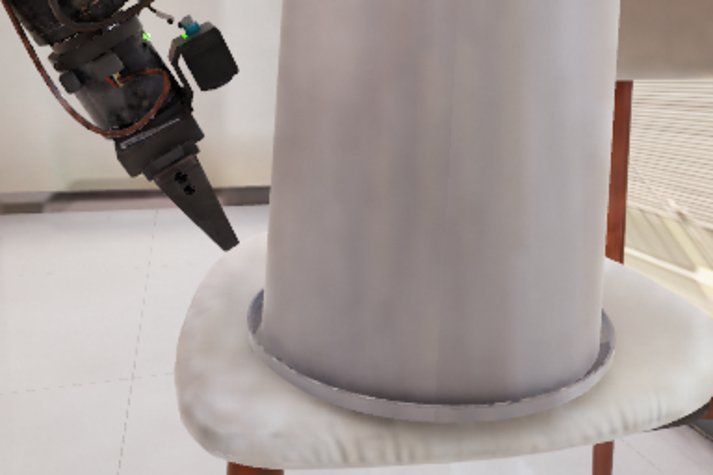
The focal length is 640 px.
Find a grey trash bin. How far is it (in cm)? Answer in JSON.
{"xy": [452, 290], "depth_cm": 30.3}
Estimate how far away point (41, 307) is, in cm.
164.5
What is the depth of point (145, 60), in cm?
39.2
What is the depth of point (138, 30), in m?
0.39
